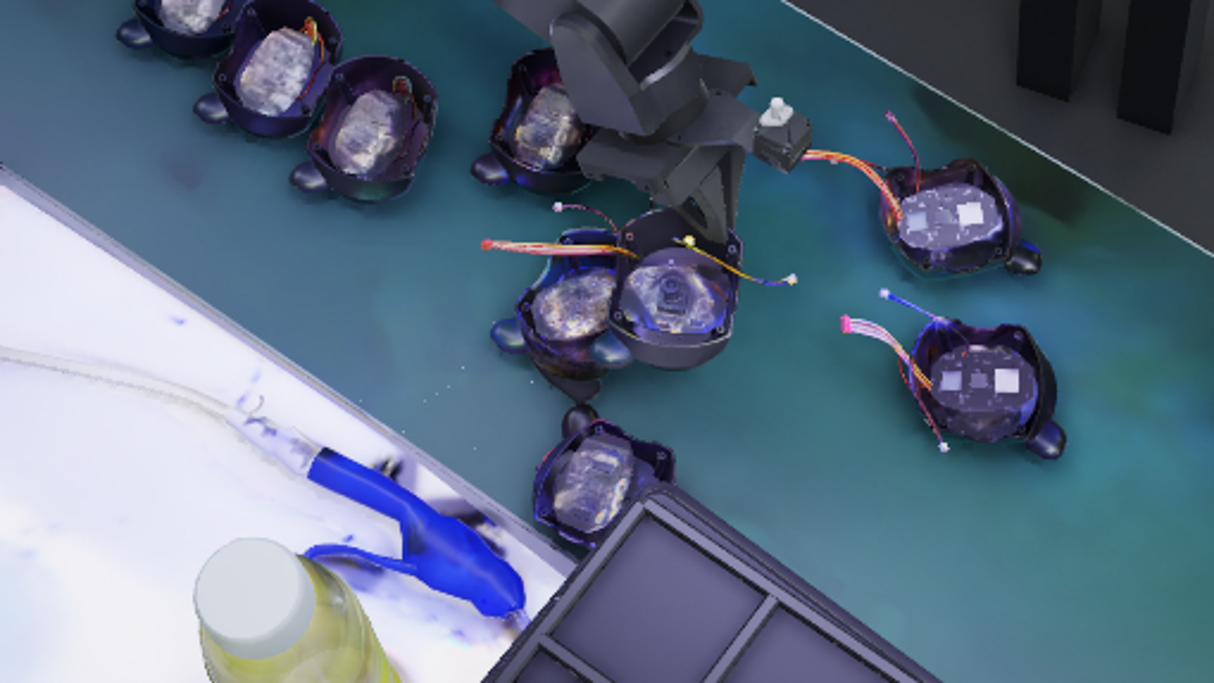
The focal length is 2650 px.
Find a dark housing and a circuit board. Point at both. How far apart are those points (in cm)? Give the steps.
Dark housing: pixel (634, 341), depth ~ 159.5 cm
Circuit board: pixel (593, 465), depth ~ 163.8 cm
Gap in the image plane ~ 8.3 cm
Depth gap = 163.8 - 159.5 = 4.3 cm
Distance = sqrt(gap in the image plane**2 + depth gap**2) = sqrt(8.3**2 + 4.3**2) = 9.3 cm
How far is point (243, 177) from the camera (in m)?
1.781
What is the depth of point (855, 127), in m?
1.769
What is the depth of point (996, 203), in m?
1.729
